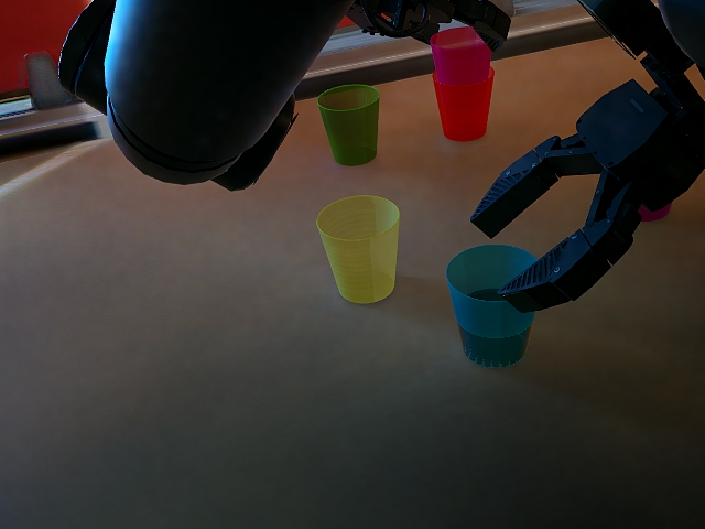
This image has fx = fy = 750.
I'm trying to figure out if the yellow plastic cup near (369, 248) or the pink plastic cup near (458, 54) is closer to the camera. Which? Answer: yellow plastic cup
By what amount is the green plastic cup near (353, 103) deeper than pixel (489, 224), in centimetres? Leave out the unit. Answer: 32.3
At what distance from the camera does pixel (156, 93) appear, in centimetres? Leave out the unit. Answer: 31.2
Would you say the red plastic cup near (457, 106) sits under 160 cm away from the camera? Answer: Yes
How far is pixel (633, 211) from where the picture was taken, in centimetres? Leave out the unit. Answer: 50.9
